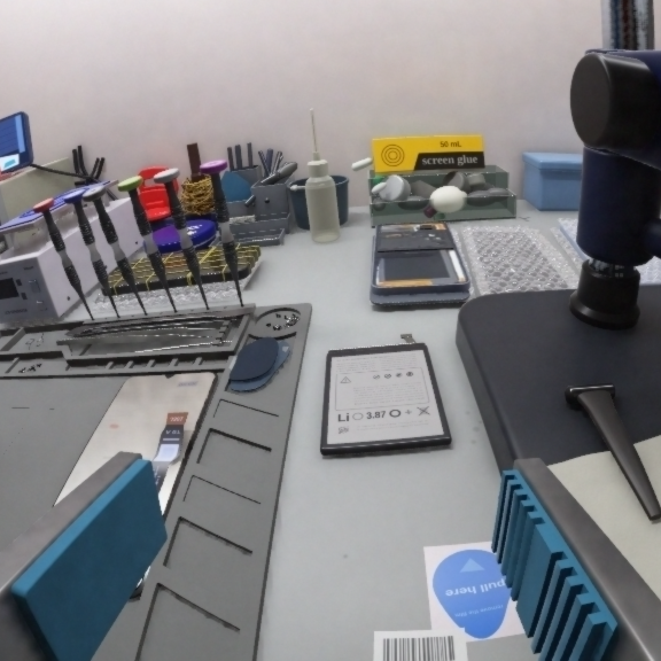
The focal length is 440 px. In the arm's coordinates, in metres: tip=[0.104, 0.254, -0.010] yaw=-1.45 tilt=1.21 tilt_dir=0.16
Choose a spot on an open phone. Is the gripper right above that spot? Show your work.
Open phone: at (407, 271)
Spot straight below the gripper: (358, 641)
Error right in the image ≈ 0.038 m
Error up in the image ≈ 0.281 m
Image right, in the arm's axes = (cos(yaw), sin(yaw)) = (cos(-1.45), sin(-1.45)) = (0.121, -0.993)
Image up, in the arm's axes = (-sin(yaw), cos(yaw)) = (0.993, 0.121)
Move = error right × image right + error up × image up = 0.038 × (0.121, -0.993) + 0.281 × (0.993, 0.121) = (0.284, -0.004) m
Target = tip + move = (0.104, 0.254) + (0.284, -0.004) = (0.388, 0.250) m
Distance to move = √(0.284² + (-0.004)²) = 0.284 m
Lined up (within 0.02 m)? 0.284 ≥ 0.02, so no
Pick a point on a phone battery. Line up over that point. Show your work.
Phone battery: at (388, 387)
Spot straight below the gripper: (358, 641)
Error right in the image ≈ 0.015 m
Error up in the image ≈ 0.141 m
Image right, in the arm's axes = (cos(yaw), sin(yaw)) = (cos(-1.45), sin(-1.45)) = (0.121, -0.993)
Image up, in the arm's axes = (-sin(yaw), cos(yaw)) = (0.993, 0.121)
Move = error right × image right + error up × image up = 0.015 × (0.121, -0.993) + 0.141 × (0.993, 0.121) = (0.142, 0.002) m
Target = tip + move = (0.104, 0.254) + (0.142, 0.002) = (0.246, 0.256) m
Distance to move = √(0.142² + 0.002²) = 0.142 m
Lined up to begin with (within 0.02 m)? 0.142 ≥ 0.02, so no
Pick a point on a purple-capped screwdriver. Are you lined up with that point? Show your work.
Purple-capped screwdriver: at (212, 170)
Spot straight below the gripper: (358, 641)
Error right in the image ≈ -0.090 m
Error up in the image ≈ 0.231 m
Image right, in the arm's axes = (cos(yaw), sin(yaw)) = (cos(-1.45), sin(-1.45)) = (0.121, -0.993)
Image up, in the arm's axes = (-sin(yaw), cos(yaw)) = (0.993, 0.121)
Move = error right × image right + error up × image up = -0.090 × (0.121, -0.993) + 0.231 × (0.993, 0.121) = (0.218, 0.117) m
Target = tip + move = (0.104, 0.254) + (0.218, 0.117) = (0.322, 0.371) m
Distance to move = √(0.218² + 0.117²) = 0.247 m
Lined up (within 0.02 m)? 0.247 ≥ 0.02, so no
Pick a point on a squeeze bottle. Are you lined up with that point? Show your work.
Squeeze bottle: at (321, 186)
Spot straight below the gripper: (358, 641)
Error right in the image ≈ -0.040 m
Error up in the image ≈ 0.405 m
Image right, in the arm's axes = (cos(yaw), sin(yaw)) = (cos(-1.45), sin(-1.45)) = (0.121, -0.993)
Image up, in the arm's axes = (-sin(yaw), cos(yaw)) = (0.993, 0.121)
Move = error right × image right + error up × image up = -0.040 × (0.121, -0.993) + 0.405 × (0.993, 0.121) = (0.397, 0.089) m
Target = tip + move = (0.104, 0.254) + (0.397, 0.089) = (0.501, 0.343) m
Distance to move = √(0.397² + 0.089²) = 0.407 m
Lined up (within 0.02 m)? 0.407 ≥ 0.02, so no
